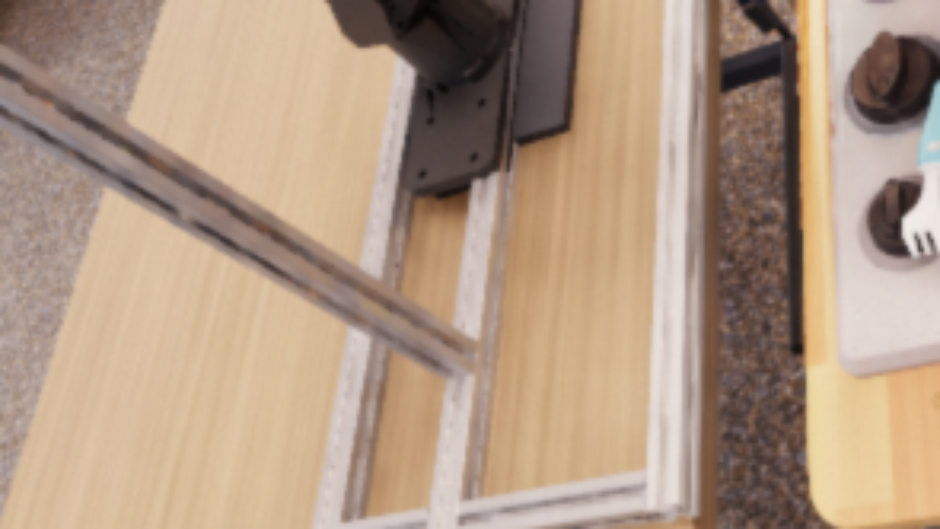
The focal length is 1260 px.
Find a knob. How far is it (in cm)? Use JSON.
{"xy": [887, 81], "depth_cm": 60.7}
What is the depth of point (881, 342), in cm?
56.7
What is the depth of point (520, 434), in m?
0.668
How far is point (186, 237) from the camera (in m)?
0.927
